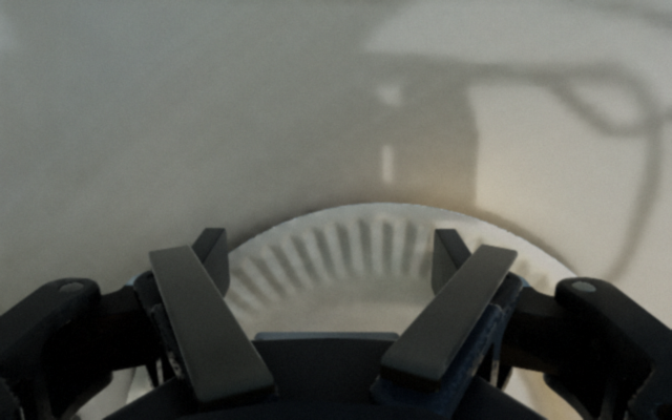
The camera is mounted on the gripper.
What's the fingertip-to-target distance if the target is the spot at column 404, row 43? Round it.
8 centimeters
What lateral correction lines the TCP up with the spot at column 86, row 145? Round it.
left by 10 centimeters
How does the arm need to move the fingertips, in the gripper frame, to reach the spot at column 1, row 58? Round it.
left by 12 centimeters, up by 6 centimeters, forward by 3 centimeters
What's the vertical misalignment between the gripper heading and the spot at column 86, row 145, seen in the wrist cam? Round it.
up by 3 centimeters
